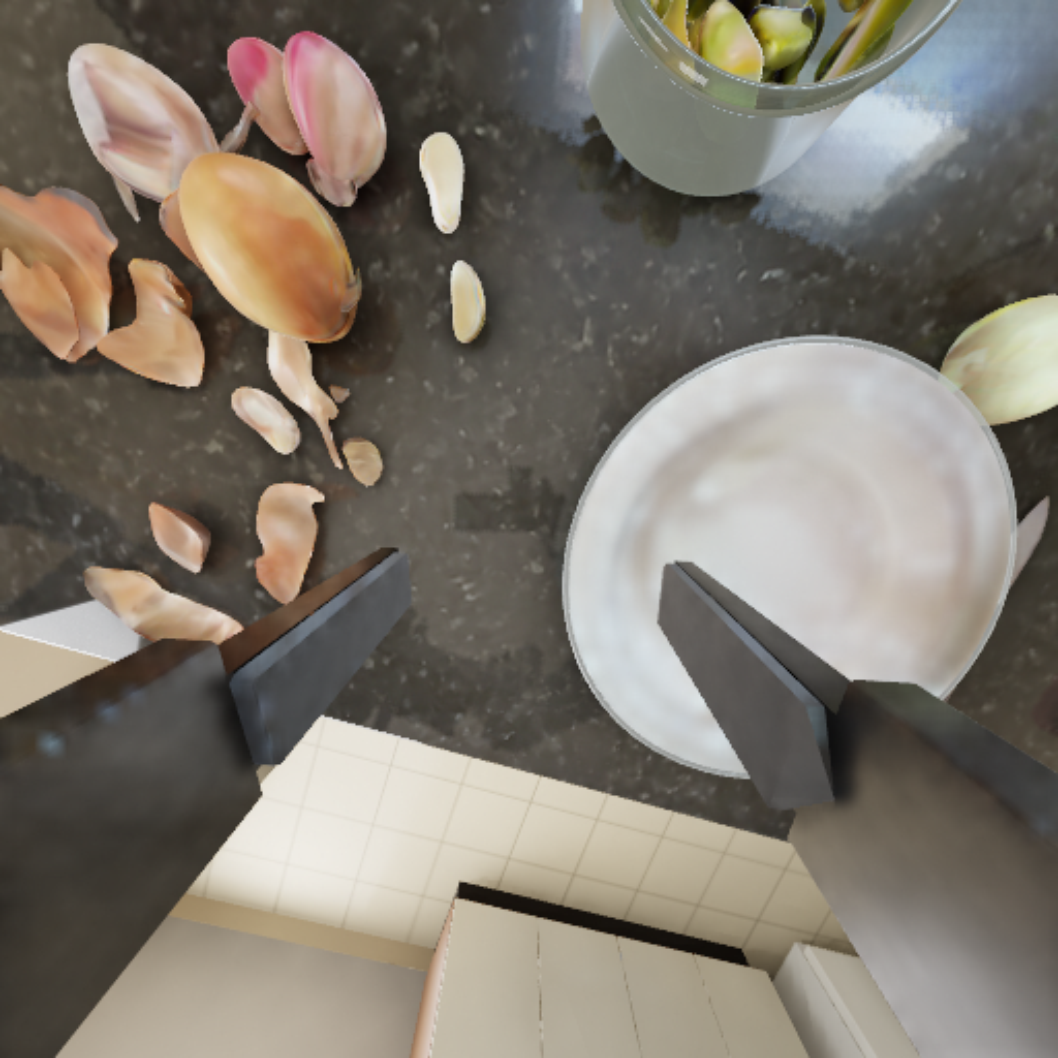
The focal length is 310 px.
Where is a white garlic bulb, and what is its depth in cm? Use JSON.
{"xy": [127, 110], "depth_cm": 11.7}
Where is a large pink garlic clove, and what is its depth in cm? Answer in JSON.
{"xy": [335, 135], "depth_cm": 12.6}
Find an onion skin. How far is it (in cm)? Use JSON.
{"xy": [182, 358], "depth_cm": 15.4}
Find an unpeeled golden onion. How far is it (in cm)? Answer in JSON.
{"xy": [267, 215], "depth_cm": 10.8}
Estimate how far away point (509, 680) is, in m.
0.192
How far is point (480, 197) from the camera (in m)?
0.152
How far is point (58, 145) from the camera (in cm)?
14.5
